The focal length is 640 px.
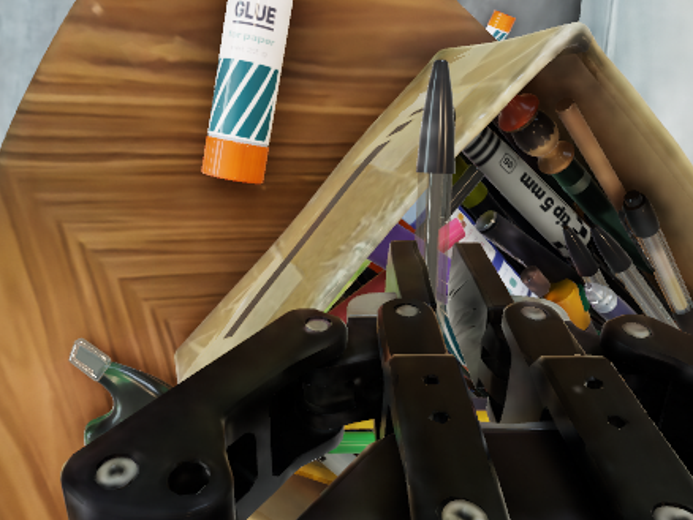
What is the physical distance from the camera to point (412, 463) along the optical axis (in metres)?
0.082

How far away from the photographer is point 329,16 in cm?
29.2

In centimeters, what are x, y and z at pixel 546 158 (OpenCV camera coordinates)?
(8.4, -4.3, 27.2)

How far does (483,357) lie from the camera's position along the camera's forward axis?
0.462ft

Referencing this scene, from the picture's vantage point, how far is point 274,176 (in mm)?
301

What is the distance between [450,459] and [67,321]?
0.822ft

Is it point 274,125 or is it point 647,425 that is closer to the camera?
point 647,425

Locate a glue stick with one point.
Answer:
(249, 97)

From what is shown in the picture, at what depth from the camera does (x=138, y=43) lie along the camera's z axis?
27.2cm

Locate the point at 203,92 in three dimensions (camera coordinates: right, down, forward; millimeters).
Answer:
(-64, -75, 284)

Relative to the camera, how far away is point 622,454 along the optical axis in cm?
8.5

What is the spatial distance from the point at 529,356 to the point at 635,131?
0.519 ft

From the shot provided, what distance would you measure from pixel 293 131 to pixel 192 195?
0.182ft

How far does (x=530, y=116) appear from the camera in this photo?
9.92 inches

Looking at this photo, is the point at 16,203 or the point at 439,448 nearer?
the point at 439,448

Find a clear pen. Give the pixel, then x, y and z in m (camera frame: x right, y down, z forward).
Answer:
[432,228], at (0.022, -0.008, 0.166)

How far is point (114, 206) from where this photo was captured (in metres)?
0.284

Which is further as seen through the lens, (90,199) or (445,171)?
(90,199)

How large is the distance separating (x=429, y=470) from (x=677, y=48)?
736mm
